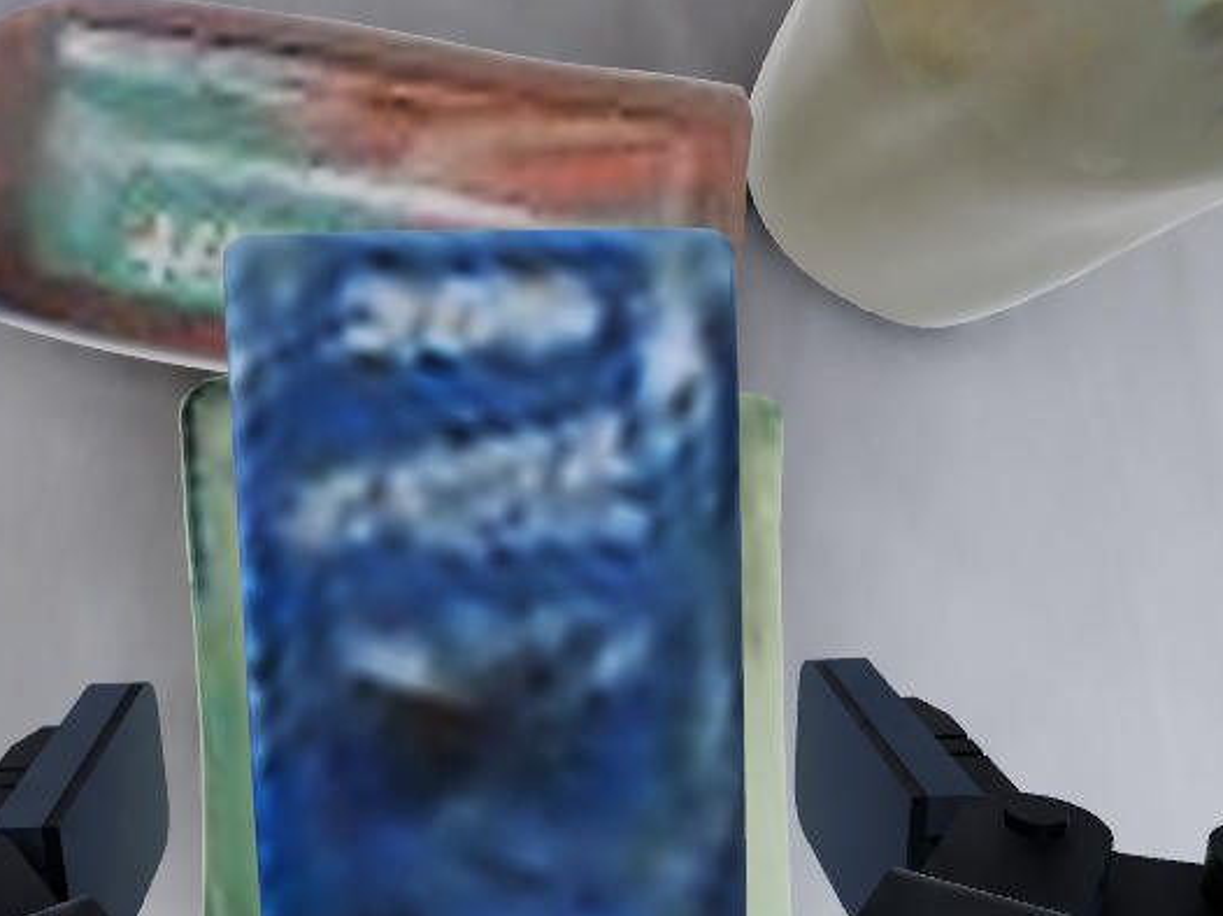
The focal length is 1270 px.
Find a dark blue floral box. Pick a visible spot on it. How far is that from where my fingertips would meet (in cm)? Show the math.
Where the fingertips would meet: pixel (479, 734), depth ≈ 15.6 cm
Dark blue floral box: pixel (498, 607), depth ≈ 12.4 cm
Forward = object depth − fingertip depth = 12.4 − 15.6 = -3.2 cm
Right of the fingertips ≈ 0.2 cm
Down from the fingertips ≈ -1.7 cm
Distance = √(forward² + right² + down²) = √((-3.2)² + 0.2² + (-1.7)²) = 3.6 cm
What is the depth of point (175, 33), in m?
0.212
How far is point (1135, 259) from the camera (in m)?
0.264
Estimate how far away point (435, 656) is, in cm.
12.4
